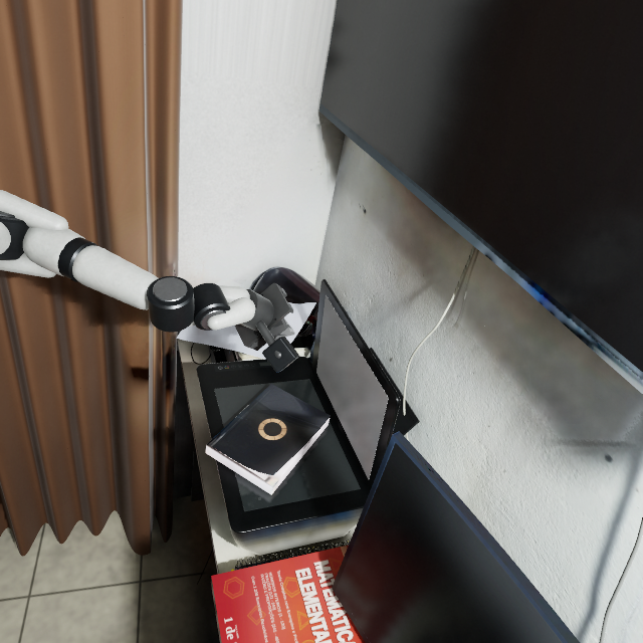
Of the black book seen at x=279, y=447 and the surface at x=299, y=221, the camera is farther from the surface at x=299, y=221.
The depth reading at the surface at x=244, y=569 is 83.9 centimetres.
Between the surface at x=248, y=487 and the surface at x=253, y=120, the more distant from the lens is the surface at x=253, y=120.
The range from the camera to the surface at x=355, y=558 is 74.0 centimetres.
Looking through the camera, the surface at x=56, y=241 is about 73.0 centimetres away.
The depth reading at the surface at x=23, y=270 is 75.6 centimetres.
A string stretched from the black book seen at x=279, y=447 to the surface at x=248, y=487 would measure 9.4 centimetres.
